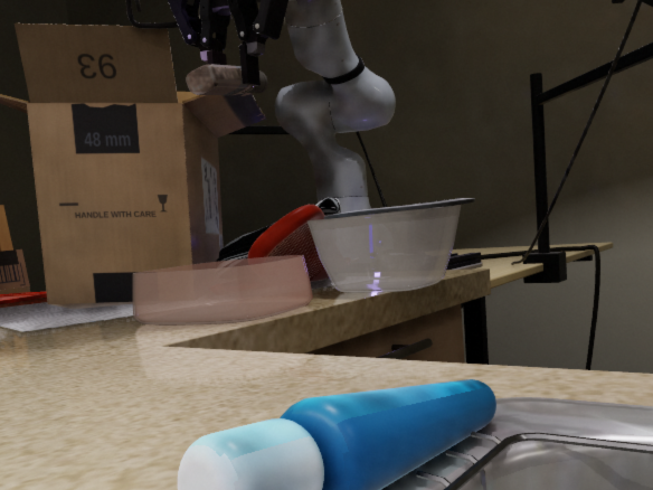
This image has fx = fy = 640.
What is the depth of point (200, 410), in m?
0.29
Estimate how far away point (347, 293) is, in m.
0.77
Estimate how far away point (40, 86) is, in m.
0.73
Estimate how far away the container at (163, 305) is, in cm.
60.0
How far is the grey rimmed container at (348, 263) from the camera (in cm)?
76.8
